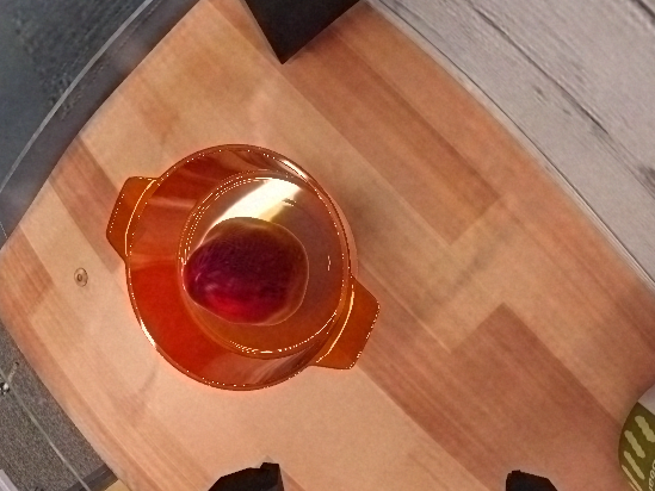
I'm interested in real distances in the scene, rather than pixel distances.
Distance of pixel 300,51 relative to pixel 510,292?

132 millimetres

In this picture, how far from the camera is pixel 218,293?

150 millimetres

For this image, determine the depth of pixel 552,478.

177 millimetres

Need depth of pixel 510,292 from the camera.

181 millimetres

Tell me how far into the scene pixel 300,51 sits, measured from the camera.

198 millimetres

Let me know the depth of pixel 465,142.

184 millimetres

distance camera pixel 144,157

212 millimetres

